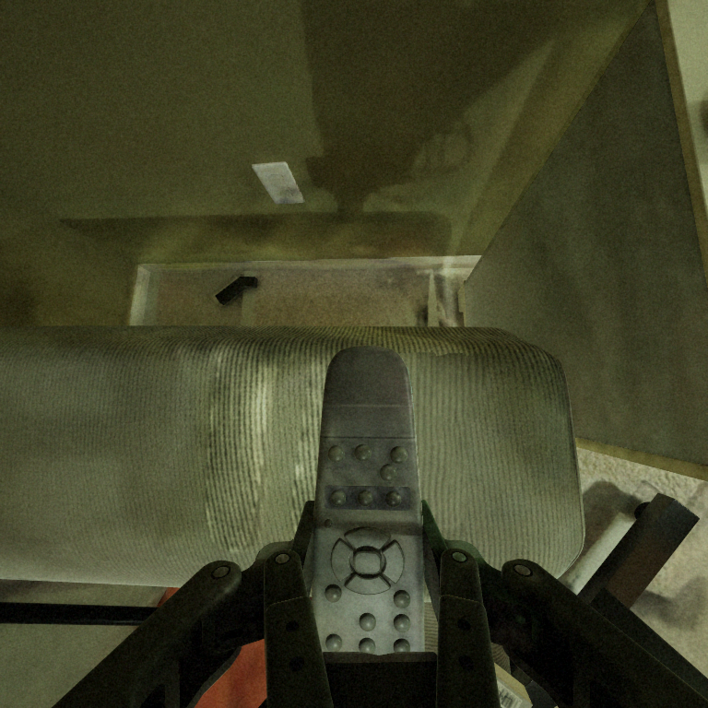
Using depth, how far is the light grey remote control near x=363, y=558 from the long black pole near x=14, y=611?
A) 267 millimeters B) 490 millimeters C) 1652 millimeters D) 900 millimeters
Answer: B
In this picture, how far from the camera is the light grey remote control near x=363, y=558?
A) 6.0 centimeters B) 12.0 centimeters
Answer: B
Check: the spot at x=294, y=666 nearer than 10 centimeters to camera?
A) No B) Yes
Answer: B
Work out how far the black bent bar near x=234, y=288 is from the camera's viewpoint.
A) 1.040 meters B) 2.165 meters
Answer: A
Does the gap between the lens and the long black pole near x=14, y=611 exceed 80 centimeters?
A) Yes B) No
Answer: B
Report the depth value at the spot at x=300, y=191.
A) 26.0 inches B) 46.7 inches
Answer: A
